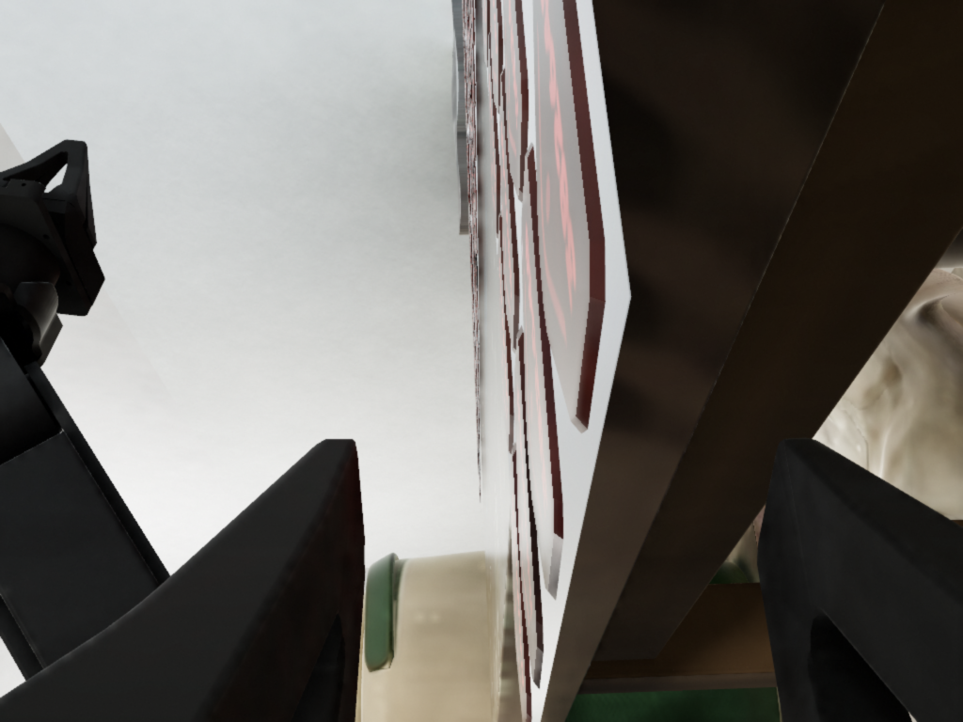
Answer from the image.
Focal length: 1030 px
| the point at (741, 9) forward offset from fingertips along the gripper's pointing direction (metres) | 0.028 |
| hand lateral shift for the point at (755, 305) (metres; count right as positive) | 0.058 |
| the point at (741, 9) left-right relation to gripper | right |
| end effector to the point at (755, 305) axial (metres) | 0.145 |
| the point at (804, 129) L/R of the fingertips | right |
